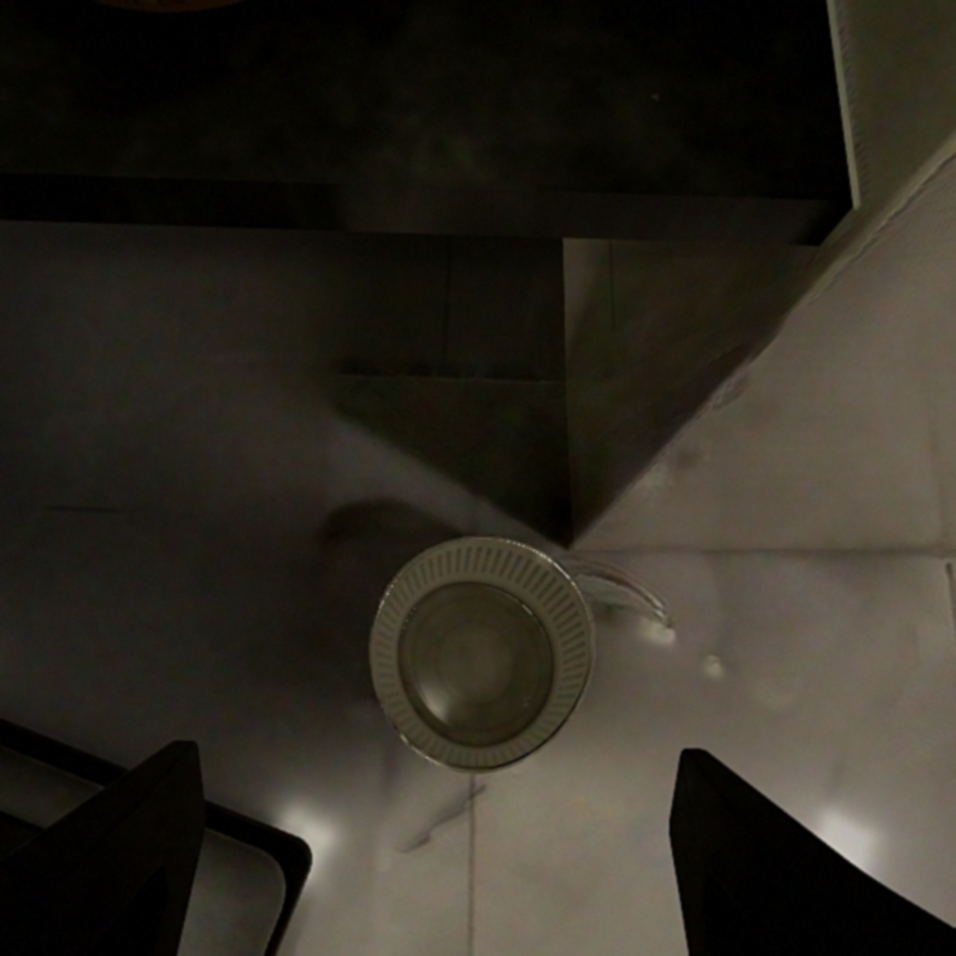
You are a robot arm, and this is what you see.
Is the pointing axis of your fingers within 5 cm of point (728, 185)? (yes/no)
No.
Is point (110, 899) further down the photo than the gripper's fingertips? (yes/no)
Yes.
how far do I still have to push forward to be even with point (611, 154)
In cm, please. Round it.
~27 cm.
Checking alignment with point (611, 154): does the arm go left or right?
Right.
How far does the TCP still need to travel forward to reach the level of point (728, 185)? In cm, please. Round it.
~26 cm.
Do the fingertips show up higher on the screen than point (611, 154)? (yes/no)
No.
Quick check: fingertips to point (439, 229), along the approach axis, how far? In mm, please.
~284 mm.
